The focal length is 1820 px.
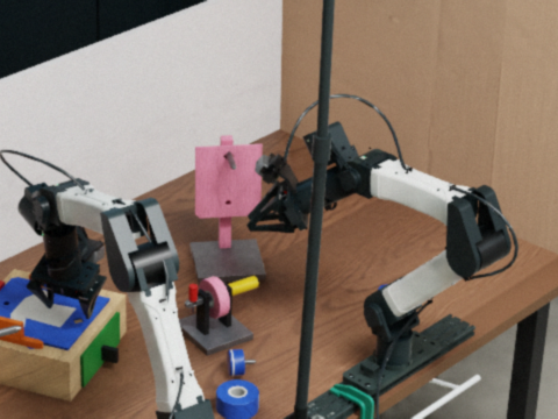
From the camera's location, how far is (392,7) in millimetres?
3635

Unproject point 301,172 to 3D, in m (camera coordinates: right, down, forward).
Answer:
(0.048, -0.077, 3.838)

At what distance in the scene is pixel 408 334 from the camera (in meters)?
3.165

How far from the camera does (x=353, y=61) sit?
376.8 cm

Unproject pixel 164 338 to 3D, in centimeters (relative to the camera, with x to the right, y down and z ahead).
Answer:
(-17.6, 19.7, 280.0)

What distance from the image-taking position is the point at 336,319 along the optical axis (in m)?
3.357

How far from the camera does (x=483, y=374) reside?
14.796 feet

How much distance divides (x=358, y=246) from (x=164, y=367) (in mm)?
869

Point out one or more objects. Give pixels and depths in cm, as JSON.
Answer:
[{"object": "pink disc", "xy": [221, 304], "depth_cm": 323.1}, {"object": "blue roll", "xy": [228, 403], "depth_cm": 306.4}, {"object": "wooden box", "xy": [31, 363], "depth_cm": 310.0}, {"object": "blue cylinder", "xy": [234, 360], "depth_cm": 316.5}]

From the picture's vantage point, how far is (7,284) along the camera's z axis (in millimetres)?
3265

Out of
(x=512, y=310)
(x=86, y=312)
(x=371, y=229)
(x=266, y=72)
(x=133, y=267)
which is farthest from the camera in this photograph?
(x=266, y=72)

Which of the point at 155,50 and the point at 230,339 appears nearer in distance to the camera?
the point at 230,339

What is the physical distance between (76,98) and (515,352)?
1015mm

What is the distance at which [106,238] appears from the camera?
279.6 cm

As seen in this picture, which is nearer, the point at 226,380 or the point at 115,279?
the point at 115,279

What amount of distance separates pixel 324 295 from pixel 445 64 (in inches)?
21.01

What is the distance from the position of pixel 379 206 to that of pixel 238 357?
2.216ft

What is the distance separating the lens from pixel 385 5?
11.963ft
